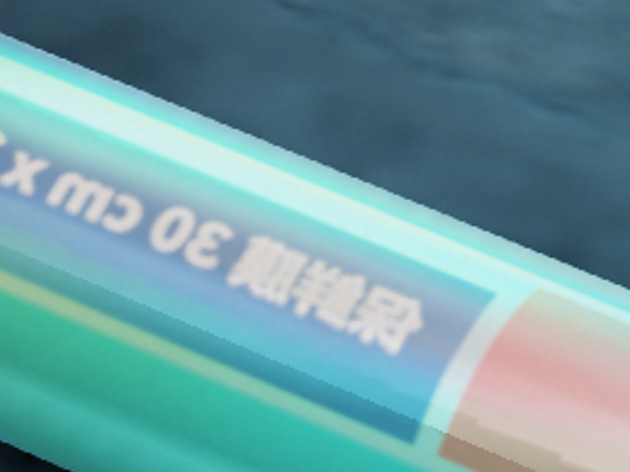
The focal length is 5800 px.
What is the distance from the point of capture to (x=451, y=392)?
0.64m

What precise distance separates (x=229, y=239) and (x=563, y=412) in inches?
1.78

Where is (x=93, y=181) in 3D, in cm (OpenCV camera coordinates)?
(-2.5, -0.6, 66.2)

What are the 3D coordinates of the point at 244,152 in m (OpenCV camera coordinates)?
(-0.008, -0.010, 0.667)

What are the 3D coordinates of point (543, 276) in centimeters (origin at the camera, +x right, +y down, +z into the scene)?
(2.6, 0.5, 65.2)

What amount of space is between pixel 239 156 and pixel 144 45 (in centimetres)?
9.2

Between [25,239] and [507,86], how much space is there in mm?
110

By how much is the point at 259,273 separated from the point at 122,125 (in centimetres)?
2.8

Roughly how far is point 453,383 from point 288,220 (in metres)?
0.03

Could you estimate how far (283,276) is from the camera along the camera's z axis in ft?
2.14

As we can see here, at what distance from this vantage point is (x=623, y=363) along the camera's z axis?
0.64 meters

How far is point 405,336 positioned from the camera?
645 millimetres

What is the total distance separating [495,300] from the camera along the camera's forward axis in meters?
0.65

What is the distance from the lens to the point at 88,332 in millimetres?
657

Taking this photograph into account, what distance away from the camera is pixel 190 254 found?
2.148 ft

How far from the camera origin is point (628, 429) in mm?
635

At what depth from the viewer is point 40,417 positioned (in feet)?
2.19
